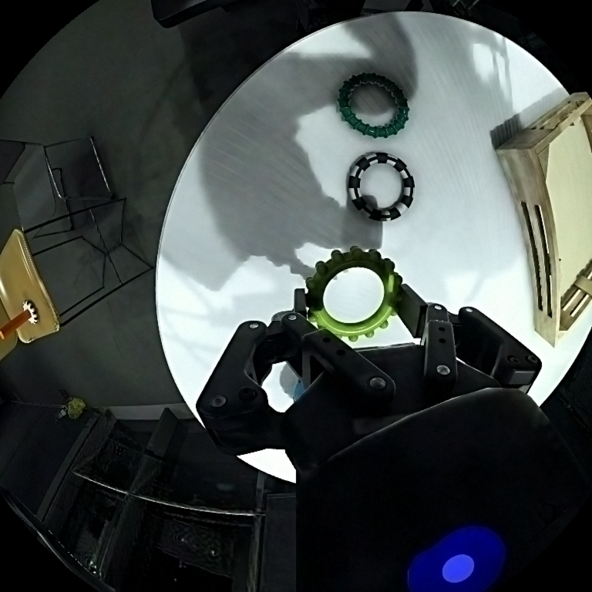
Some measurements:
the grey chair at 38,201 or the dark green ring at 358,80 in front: The dark green ring
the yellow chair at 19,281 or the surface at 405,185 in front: The surface at 405,185
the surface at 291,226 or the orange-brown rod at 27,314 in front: The surface at 291,226
